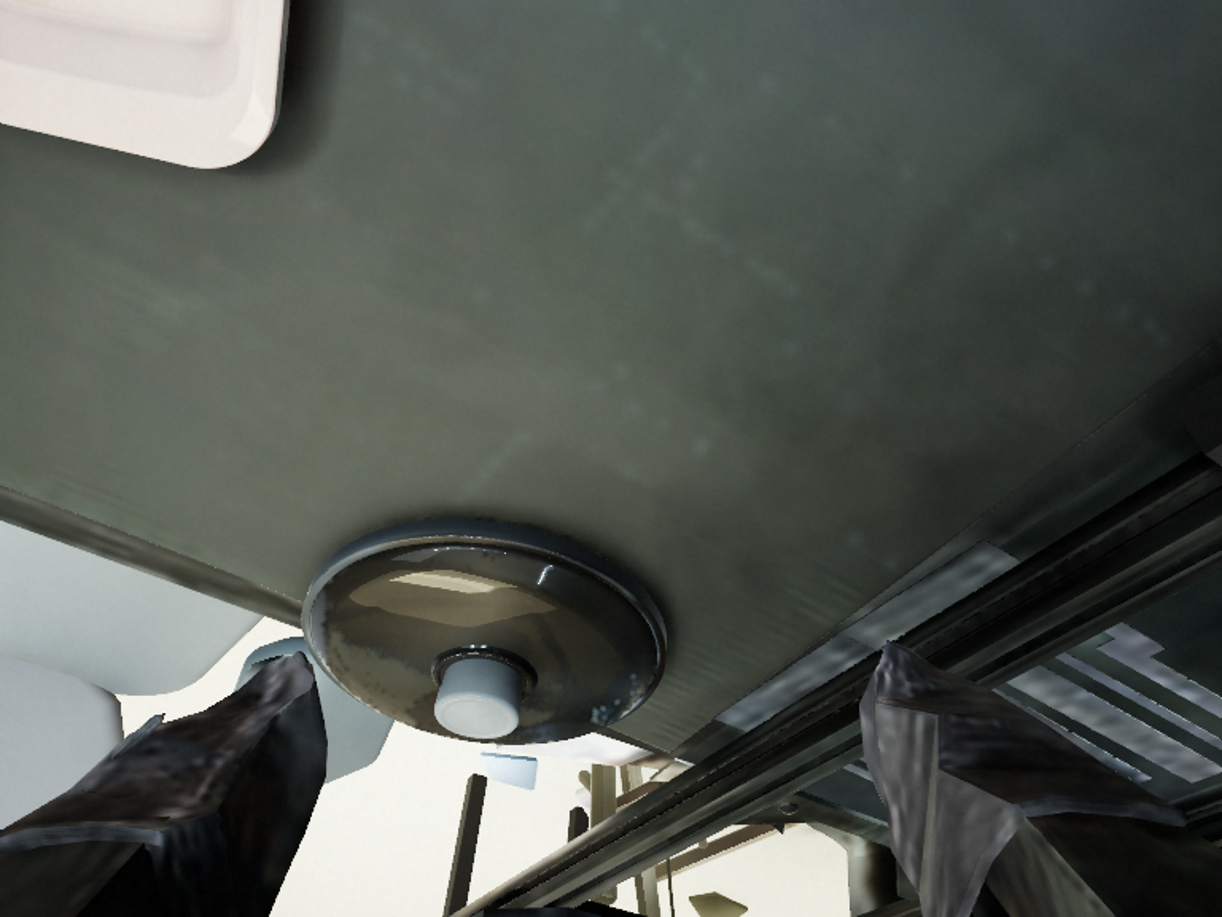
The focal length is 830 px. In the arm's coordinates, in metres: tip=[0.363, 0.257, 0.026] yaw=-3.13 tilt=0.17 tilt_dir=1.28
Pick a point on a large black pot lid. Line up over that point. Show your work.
Large black pot lid: pixel (435, 667)
Where the gripper would land: (628, 201)
Offset right in the image ~ -0.059 m
Offset up in the image ~ -0.151 m
Image right, in the arm's axes = (cos(yaw), sin(yaw)) = (cos(-3.13), sin(-3.13)) = (-1.000, -0.012)
Image up, in the arm's axes = (-sin(yaw), cos(yaw)) = (0.012, -1.000)
Move = offset right * image right + offset up * image up = -0.059 * (-1.000, -0.012) + (-0.151) * (0.012, -1.000) = (0.057, 0.152) m
New position = tip + move = (0.363, 0.257) + (0.057, 0.152) = (0.420, 0.409) m
Distance to move = sqrt(0.057**2 + 0.152**2) = 0.162 m
Lined up to begin with (within 0.02 m)? 0.162 >= 0.02, so no
